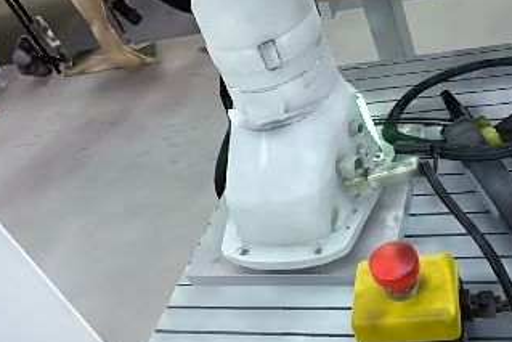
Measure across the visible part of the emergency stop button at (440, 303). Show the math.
Physical span: about 11.9 cm
Edge pixels: (353, 303), (500, 303)
Span in pixels = 500 - 353 = 147 px
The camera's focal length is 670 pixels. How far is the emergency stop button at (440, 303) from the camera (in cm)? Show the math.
Depth = focal length * physical span / span in pixels = 670 * 11.9 / 147 = 54.2 cm
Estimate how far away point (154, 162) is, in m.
2.35
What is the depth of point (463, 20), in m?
2.45
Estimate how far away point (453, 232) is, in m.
0.67
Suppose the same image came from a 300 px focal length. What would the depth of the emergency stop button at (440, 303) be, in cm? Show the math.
Depth = focal length * physical span / span in pixels = 300 * 11.9 / 147 = 24.3 cm
